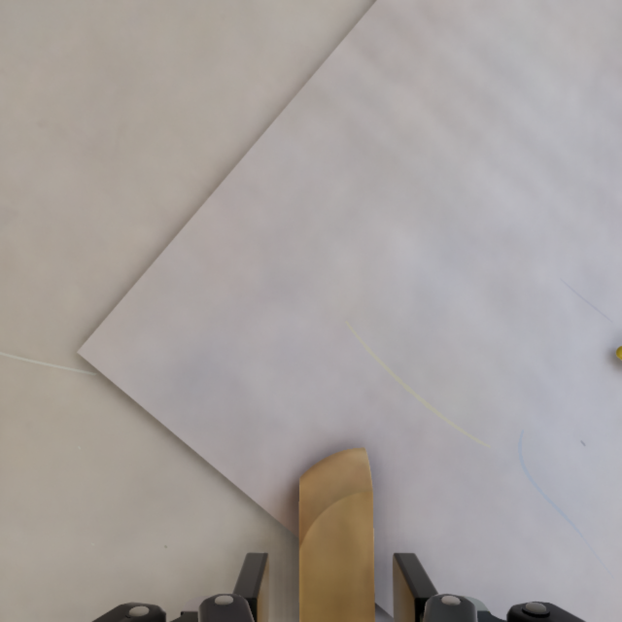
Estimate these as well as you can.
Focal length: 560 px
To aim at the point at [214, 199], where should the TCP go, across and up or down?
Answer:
4.2 cm to the left; 13.0 cm up
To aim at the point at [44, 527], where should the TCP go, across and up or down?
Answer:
10.0 cm to the left; 1.3 cm up
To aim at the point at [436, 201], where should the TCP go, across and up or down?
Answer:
4.0 cm to the right; 12.9 cm up
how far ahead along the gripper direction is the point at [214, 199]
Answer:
about 1.5 cm
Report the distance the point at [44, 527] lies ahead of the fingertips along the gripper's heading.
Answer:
about 1.8 cm
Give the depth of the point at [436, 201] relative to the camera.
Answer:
about 20.5 cm
